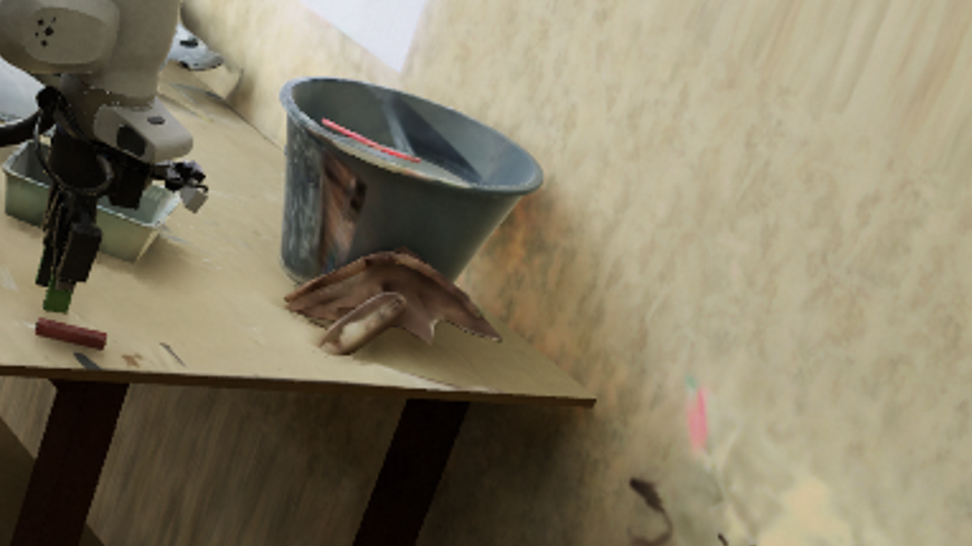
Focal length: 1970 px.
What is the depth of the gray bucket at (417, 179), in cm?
212.3
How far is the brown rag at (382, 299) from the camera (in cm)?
206.9
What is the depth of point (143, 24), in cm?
173.1
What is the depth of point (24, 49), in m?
1.69
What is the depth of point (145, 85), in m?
1.77
